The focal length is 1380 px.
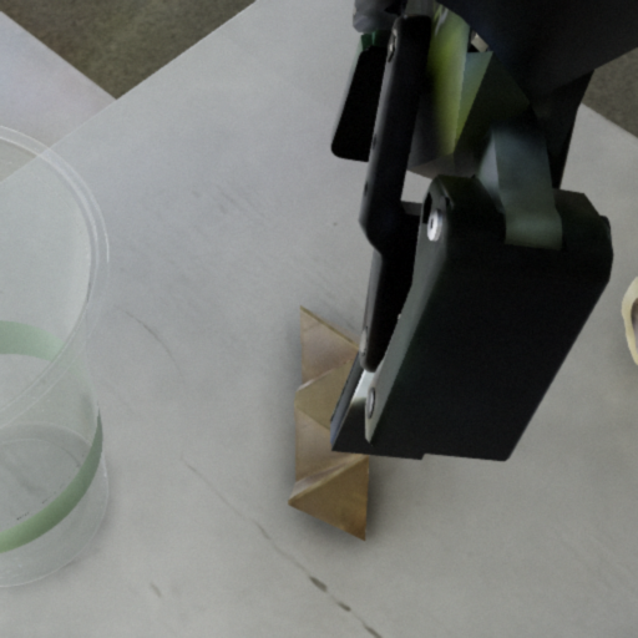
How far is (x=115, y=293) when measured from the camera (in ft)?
1.408

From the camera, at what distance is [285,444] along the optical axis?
0.395 meters

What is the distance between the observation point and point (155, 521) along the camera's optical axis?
15.09 inches

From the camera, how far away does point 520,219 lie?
0.212 m

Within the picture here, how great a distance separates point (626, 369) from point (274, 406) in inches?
4.06

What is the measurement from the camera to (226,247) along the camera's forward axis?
17.20 inches

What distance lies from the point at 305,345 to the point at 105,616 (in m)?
0.094

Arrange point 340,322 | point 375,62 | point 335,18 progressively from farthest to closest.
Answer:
point 335,18 > point 340,322 > point 375,62

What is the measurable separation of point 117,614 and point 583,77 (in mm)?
209

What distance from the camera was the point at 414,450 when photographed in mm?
248

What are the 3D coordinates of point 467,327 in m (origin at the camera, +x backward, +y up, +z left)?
(-0.220, -0.001, -0.024)

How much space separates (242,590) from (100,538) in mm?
43

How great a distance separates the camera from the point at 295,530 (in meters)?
0.379

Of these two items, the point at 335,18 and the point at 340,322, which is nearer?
the point at 340,322

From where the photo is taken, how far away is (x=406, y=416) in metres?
0.240

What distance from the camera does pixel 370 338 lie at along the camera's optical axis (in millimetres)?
261

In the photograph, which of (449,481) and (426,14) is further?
(449,481)

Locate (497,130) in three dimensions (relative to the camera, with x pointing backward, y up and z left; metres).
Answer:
(-0.225, 0.031, -0.029)

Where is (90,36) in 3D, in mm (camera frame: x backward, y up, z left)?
(-2029, 416, 337)

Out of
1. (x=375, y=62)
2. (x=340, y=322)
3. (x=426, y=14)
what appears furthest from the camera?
(x=340, y=322)

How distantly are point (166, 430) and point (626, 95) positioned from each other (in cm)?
159.9

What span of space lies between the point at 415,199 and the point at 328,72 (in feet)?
0.213

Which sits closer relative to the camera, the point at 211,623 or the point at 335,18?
the point at 211,623
